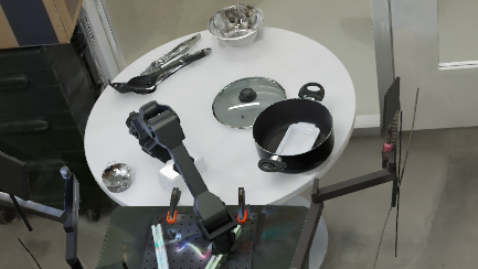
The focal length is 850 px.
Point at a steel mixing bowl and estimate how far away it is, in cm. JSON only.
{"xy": [240, 21], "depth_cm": 306.3}
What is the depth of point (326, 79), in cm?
279.1
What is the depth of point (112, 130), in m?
2.863
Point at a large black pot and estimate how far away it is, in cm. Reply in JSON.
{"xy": [271, 128], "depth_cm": 266.4}
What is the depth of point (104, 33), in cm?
331.7
